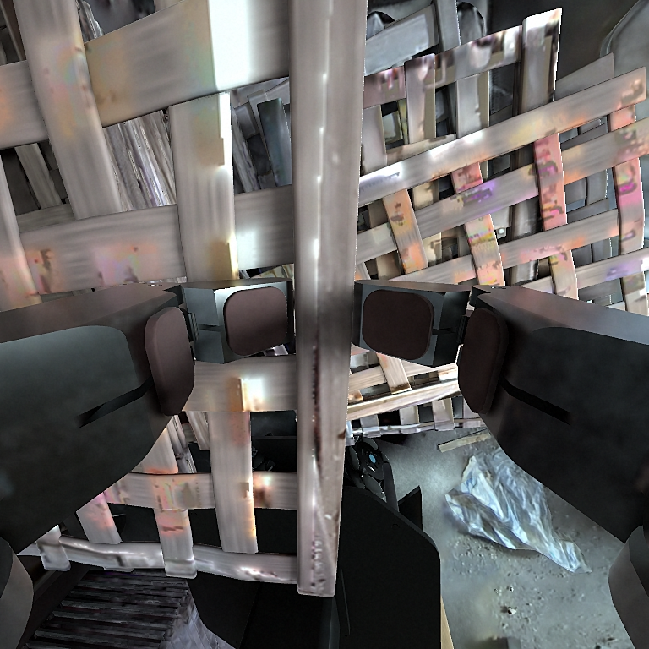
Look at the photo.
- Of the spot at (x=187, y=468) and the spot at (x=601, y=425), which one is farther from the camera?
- The spot at (x=187, y=468)
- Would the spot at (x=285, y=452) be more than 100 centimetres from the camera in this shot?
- No
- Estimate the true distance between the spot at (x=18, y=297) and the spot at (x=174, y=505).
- About 17.6 centimetres
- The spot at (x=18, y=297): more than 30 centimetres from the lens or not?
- No
